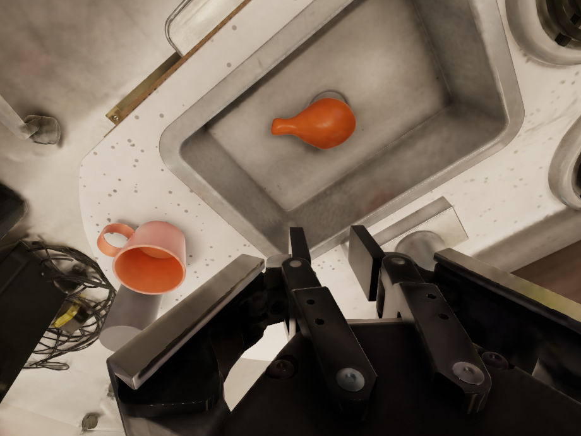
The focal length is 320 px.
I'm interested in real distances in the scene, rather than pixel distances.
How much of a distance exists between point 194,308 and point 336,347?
1.59 inches

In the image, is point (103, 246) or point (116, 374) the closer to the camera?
point (116, 374)

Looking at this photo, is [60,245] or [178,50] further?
[60,245]

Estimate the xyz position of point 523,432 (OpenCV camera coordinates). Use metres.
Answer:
(0.046, 0.042, 0.064)

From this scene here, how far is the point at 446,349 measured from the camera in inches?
2.98

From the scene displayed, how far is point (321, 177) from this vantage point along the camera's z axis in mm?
353

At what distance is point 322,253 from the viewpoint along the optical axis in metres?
0.33

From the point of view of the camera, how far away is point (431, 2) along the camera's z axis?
24.5 cm

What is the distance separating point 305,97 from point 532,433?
284mm

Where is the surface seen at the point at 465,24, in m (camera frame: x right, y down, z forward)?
(0.123, -0.136, 0.229)

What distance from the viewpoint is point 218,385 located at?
0.07 m

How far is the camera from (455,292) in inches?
4.53

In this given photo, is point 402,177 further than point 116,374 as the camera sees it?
Yes

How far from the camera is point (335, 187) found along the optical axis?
35.3 centimetres

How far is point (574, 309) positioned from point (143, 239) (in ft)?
0.84

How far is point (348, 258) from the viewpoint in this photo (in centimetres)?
17.0
